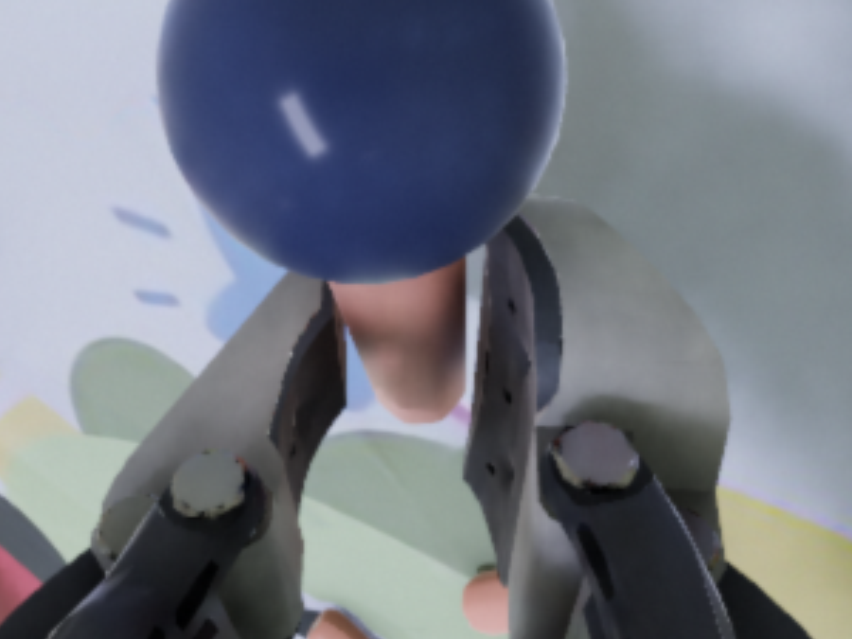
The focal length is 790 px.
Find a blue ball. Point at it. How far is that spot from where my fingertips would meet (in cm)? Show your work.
Where the fingertips would meet: at (406, 264), depth ≈ 12.9 cm
Blue ball: at (359, 83), depth ≈ 5.4 cm
Forward = object depth - fingertip depth = 5.4 - 12.9 = -7.5 cm
Right of the fingertips ≈ -0.4 cm
Down from the fingertips ≈ -1.2 cm
Distance = sqrt(forward^2 + right^2 + down^2) = sqrt((-7.5)^2 + (-0.4)^2 + (-1.2)^2) = 7.6 cm
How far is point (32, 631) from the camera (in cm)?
8.3
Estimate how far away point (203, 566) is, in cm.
7.5
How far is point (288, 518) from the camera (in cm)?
9.3
